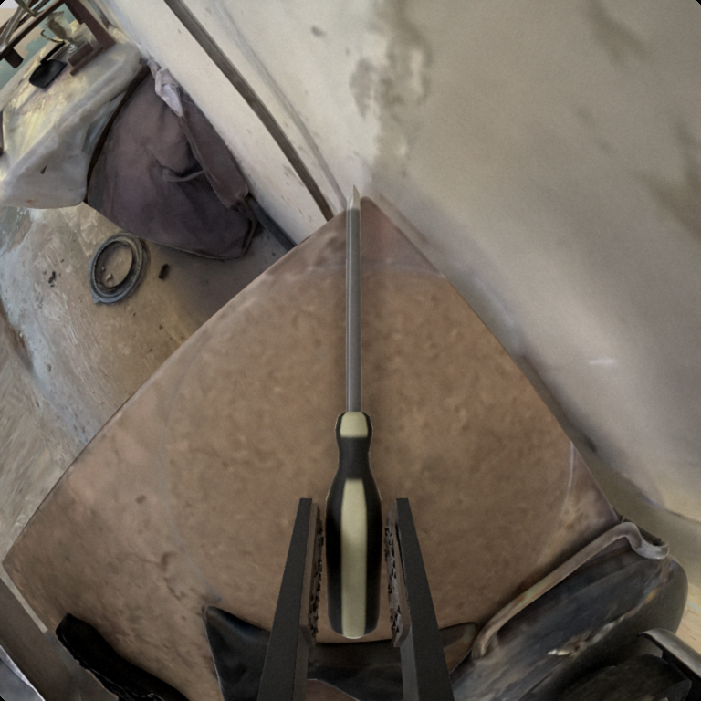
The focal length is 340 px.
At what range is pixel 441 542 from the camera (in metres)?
0.138

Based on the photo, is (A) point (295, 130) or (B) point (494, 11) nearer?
(B) point (494, 11)

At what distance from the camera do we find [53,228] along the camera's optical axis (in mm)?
935

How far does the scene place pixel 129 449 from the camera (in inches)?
5.55

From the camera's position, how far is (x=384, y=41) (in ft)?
0.385

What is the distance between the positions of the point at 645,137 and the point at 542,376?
0.711 ft

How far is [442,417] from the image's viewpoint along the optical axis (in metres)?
0.142

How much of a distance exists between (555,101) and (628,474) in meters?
0.280

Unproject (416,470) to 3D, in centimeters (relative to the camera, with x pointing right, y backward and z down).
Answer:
(2.9, -14.1, 5.3)

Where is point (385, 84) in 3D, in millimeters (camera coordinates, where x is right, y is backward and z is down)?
(19, -147, -147)

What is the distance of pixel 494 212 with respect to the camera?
16.6cm

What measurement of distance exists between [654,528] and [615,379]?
207mm

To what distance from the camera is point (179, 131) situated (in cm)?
51.9

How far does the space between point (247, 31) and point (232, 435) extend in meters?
0.304

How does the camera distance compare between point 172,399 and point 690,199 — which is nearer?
point 690,199

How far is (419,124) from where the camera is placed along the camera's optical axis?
15.6cm

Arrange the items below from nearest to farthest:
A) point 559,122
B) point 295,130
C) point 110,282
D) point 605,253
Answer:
1. point 559,122
2. point 605,253
3. point 295,130
4. point 110,282
